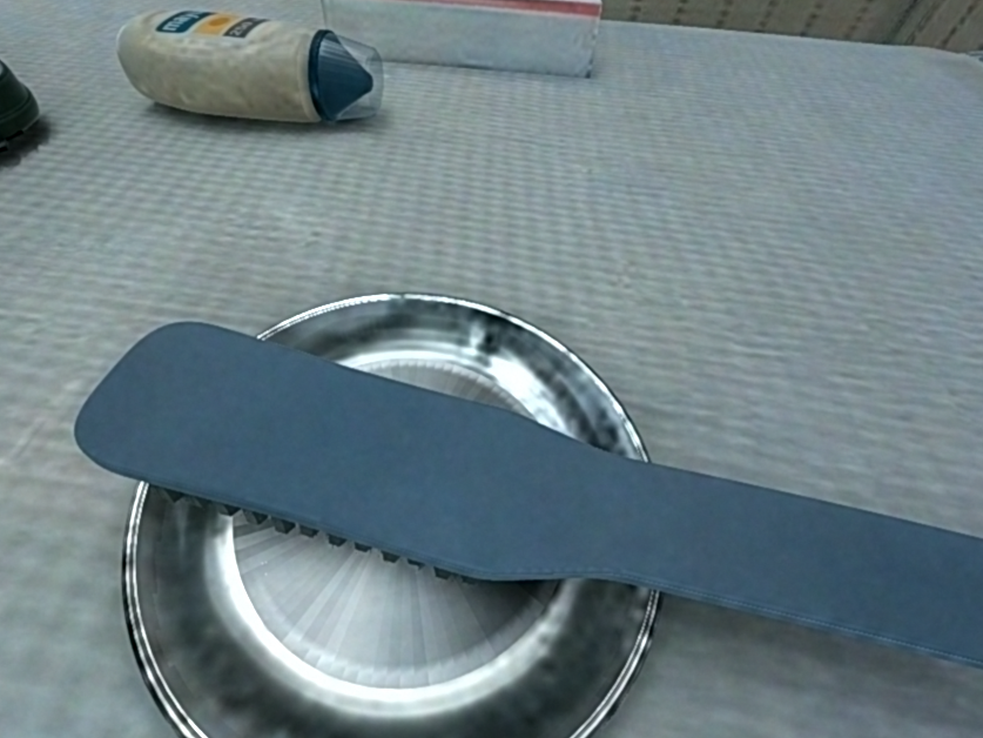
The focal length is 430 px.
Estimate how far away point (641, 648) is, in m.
0.090
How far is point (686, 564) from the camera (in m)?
0.084
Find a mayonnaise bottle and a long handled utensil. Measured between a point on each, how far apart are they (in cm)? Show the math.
Mayonnaise bottle: at (199, 64), depth: about 23.3 cm
Long handled utensil: at (604, 522), depth: about 8.8 cm
Difference in the image plane: about 26.0 cm
Depth difference = 23.3 - 8.8 = 14.5 cm
Total distance = sqrt(difference in the image plane^2 + depth difference^2) = sqrt(26.0^2 + 14.5^2) = 29.8 cm
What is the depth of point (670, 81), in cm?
33.0
